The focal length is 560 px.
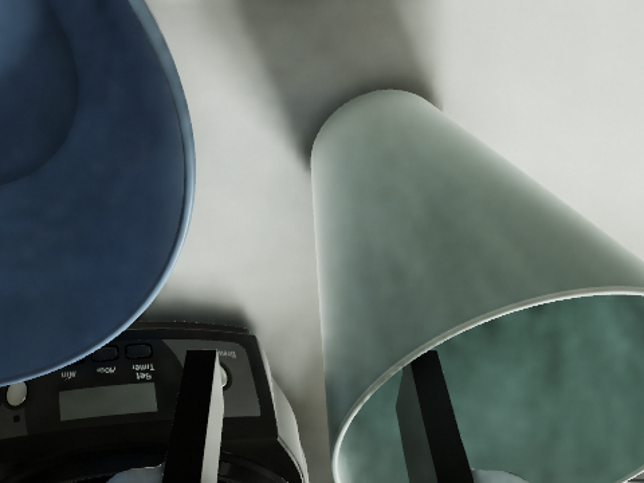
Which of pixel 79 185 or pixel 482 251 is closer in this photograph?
pixel 482 251

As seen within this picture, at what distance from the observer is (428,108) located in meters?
0.195

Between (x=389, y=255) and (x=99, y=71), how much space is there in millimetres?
119

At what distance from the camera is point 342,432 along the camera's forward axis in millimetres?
116

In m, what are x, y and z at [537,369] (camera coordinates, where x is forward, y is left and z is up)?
(0.177, -0.066, -0.039)

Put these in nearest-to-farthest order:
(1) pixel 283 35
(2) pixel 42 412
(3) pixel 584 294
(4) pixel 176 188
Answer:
(3) pixel 584 294, (4) pixel 176 188, (1) pixel 283 35, (2) pixel 42 412

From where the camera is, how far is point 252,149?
21.6 cm

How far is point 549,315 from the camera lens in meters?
0.179

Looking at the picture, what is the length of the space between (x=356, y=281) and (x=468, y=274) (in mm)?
30

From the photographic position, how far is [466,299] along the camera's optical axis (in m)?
0.106

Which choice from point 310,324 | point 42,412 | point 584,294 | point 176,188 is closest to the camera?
point 584,294

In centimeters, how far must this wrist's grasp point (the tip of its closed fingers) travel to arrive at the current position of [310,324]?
15.1

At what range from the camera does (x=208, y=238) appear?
0.238m

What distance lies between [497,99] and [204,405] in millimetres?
169

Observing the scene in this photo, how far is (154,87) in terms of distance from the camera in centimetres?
16.8

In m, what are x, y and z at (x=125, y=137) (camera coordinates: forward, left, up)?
(0.189, 0.068, 0.036)

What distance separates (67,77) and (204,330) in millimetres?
126

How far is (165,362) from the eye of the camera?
0.247 m

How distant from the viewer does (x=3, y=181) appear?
200 millimetres

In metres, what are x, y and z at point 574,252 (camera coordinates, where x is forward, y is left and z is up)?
(0.112, -0.049, -0.002)

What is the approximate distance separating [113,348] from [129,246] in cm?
7.7

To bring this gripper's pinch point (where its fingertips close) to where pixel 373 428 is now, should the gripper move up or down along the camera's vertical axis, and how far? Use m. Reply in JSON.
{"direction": "down", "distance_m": 0.023}

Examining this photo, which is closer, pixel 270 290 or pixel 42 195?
pixel 42 195

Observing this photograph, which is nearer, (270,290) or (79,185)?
(79,185)

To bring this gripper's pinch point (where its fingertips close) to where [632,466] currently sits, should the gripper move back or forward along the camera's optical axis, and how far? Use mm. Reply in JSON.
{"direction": "forward", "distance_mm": 18}

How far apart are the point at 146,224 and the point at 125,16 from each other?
64 mm

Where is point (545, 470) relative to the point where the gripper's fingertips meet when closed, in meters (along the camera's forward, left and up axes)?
(0.030, -0.065, -0.034)
